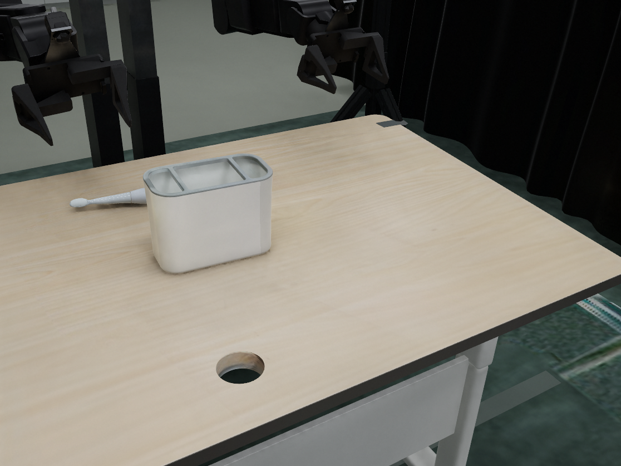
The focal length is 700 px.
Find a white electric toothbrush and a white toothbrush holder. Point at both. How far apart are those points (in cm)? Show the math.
White electric toothbrush: at (141, 199), depth ~ 98.0 cm
White toothbrush holder: at (211, 214), depth ~ 83.2 cm
Offset in the image plane ~ 13.4 cm
Depth offset = 98.0 - 83.2 = 14.8 cm
Straight-line distance = sqrt(offset in the image plane**2 + depth offset**2) = sqrt(13.4**2 + 14.8**2) = 20.0 cm
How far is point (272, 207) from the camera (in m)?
1.01
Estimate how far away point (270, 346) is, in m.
0.76
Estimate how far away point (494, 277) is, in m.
0.90
